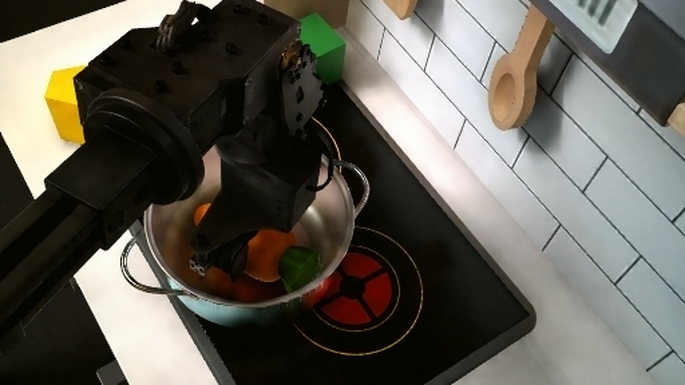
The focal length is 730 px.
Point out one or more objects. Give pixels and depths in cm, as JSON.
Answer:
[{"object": "wooden spoon", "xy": [507, 76], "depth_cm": 42.2}]

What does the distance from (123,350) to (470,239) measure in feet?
0.76

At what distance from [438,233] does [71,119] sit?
25.7 centimetres

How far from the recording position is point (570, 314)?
0.48 meters

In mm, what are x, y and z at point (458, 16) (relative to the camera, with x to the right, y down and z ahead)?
(74, -113, 470)

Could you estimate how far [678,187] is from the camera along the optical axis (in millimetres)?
373

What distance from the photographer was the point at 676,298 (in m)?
0.41

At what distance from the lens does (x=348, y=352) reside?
1.457ft

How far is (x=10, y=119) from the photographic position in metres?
0.52

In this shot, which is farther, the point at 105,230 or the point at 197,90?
the point at 197,90

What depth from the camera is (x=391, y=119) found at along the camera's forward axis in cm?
55.2

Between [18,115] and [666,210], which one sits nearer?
[666,210]

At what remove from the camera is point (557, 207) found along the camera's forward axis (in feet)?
1.53

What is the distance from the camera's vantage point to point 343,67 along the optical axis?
57.6 centimetres

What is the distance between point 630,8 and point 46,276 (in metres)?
0.20

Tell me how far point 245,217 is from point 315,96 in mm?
79

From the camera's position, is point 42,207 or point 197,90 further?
point 197,90

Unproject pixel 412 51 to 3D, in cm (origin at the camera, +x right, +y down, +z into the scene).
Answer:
(5.1, -10.2, 53.3)
